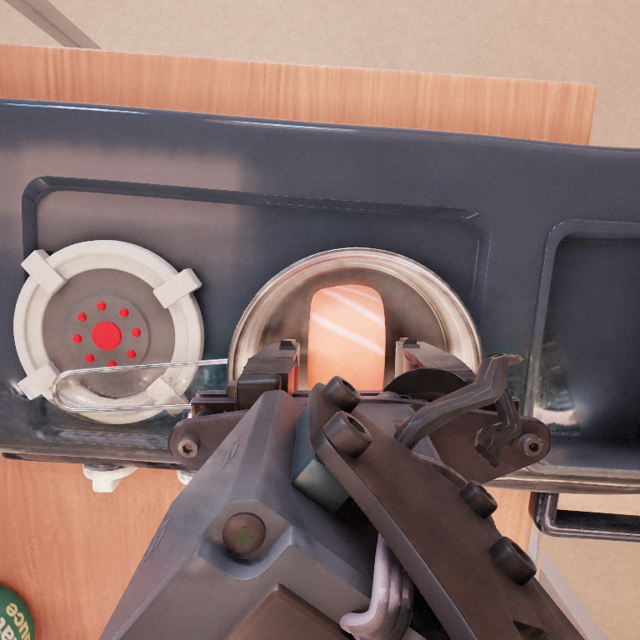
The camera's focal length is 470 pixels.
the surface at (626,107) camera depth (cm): 90.7
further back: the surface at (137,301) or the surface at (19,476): surface at (19,476)
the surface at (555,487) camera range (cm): 21.6
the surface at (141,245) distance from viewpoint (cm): 20.3
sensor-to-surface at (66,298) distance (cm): 20.3
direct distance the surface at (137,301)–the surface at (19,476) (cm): 14.7
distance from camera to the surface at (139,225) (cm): 20.2
